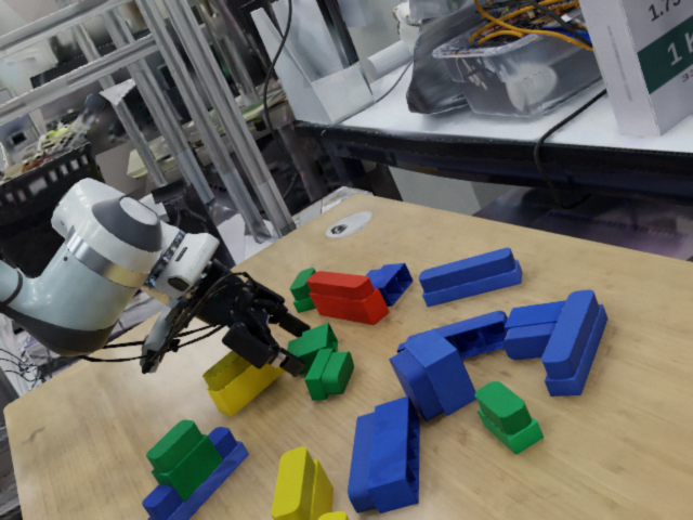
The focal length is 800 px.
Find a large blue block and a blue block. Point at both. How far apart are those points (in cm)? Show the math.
Large blue block: at (389, 466), depth ≈ 73.5 cm
Blue block: at (447, 378), depth ≈ 80.7 cm
Gap in the image plane ≈ 9.4 cm
Depth gap = 80.7 - 73.5 = 7.2 cm
Total distance = sqrt(gap in the image plane^2 + depth gap^2) = sqrt(9.4^2 + 7.2^2) = 11.8 cm
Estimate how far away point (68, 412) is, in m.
1.241
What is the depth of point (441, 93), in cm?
149.7
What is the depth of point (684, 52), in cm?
104.8
